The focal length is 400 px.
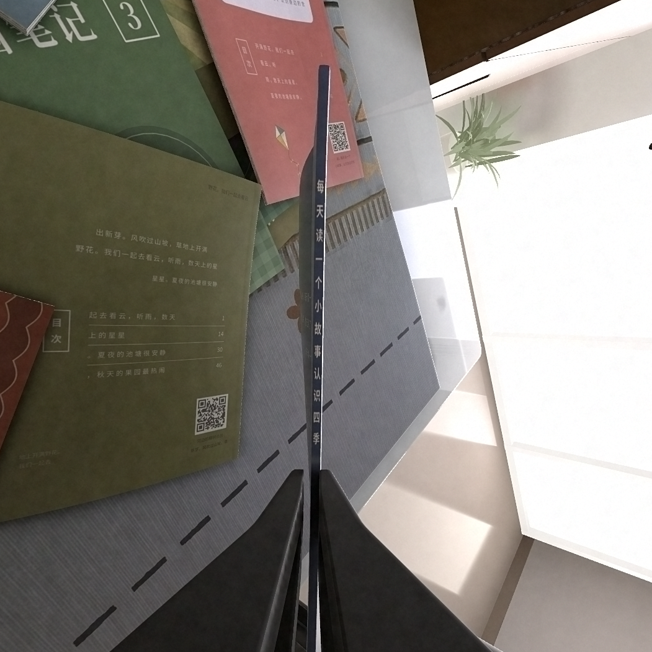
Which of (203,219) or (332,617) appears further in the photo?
(203,219)

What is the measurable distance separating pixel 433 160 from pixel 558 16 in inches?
8.47

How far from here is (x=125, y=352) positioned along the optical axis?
0.256 metres

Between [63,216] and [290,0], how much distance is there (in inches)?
11.38

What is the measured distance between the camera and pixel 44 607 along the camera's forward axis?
24.4 centimetres

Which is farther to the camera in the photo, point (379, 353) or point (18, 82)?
point (379, 353)

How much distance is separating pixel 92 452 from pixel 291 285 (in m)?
0.208

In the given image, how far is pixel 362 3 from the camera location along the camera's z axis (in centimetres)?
44.1

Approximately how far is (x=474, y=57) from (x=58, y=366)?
0.623 metres

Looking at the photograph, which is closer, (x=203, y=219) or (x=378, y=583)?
(x=378, y=583)

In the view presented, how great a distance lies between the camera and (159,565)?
0.294m

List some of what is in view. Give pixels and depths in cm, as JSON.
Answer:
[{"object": "olive green book", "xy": [187, 242], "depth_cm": 27.7}, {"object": "blue book", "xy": [315, 188], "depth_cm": 9.9}]

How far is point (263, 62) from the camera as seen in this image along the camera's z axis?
0.330 m

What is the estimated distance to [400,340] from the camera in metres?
0.507

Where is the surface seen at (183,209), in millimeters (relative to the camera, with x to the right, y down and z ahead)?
(-96, -79, 271)

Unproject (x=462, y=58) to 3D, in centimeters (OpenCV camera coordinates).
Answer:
(19.3, -37.5, 56.2)

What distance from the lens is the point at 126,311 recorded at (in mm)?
254

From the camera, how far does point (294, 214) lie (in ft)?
1.217
